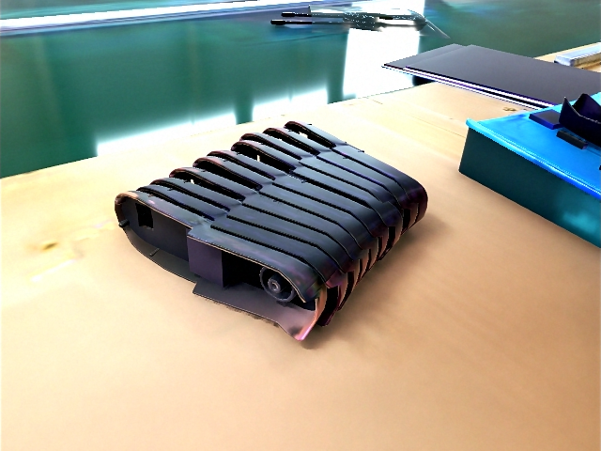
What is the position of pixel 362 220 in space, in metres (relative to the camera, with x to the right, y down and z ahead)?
(0.023, -0.002, 0.191)

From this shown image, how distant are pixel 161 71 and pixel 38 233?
0.289 meters

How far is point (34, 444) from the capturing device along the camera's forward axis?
13.6cm

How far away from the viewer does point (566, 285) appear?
205 mm

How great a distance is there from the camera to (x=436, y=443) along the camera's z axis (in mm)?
141

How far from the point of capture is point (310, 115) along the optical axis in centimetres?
35.8

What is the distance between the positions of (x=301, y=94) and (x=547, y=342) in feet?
1.013

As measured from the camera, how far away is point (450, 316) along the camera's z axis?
0.186m

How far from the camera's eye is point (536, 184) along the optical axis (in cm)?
24.8

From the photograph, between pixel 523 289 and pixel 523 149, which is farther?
pixel 523 149

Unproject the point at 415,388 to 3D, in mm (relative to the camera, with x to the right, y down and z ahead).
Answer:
(36, 51, 158)

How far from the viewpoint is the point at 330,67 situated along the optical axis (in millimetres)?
507

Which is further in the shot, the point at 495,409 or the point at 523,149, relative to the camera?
the point at 523,149

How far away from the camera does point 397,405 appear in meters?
0.152

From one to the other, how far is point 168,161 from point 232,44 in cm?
32.9

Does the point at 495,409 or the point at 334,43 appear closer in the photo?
the point at 495,409

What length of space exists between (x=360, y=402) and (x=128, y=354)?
76 mm
